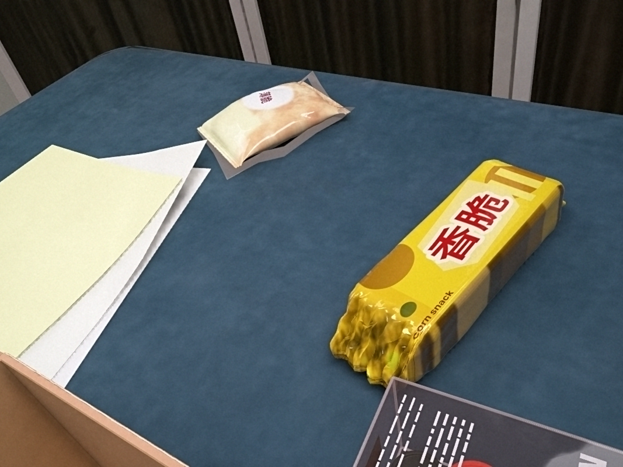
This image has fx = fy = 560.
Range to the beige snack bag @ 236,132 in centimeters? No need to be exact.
around 53 centimeters
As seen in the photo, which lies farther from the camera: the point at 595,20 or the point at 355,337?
the point at 595,20
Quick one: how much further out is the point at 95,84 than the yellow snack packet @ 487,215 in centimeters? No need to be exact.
around 35 centimeters
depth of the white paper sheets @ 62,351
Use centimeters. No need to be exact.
around 39 centimeters
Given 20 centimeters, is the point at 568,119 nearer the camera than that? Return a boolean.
false
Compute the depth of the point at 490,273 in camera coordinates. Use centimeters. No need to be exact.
around 34 centimeters
